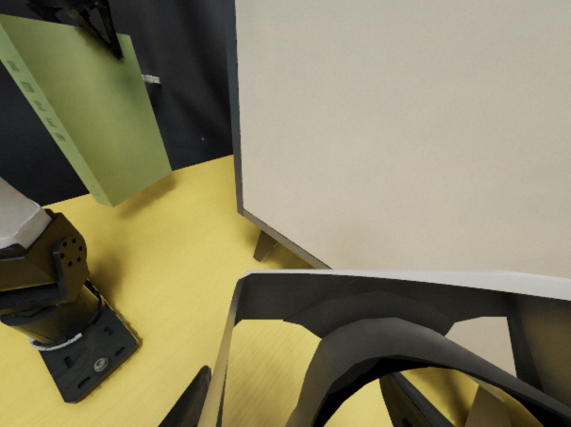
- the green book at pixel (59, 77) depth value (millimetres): 252
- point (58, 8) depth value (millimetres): 264
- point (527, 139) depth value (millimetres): 91
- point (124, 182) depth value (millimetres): 373
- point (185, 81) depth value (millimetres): 767
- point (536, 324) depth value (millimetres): 19
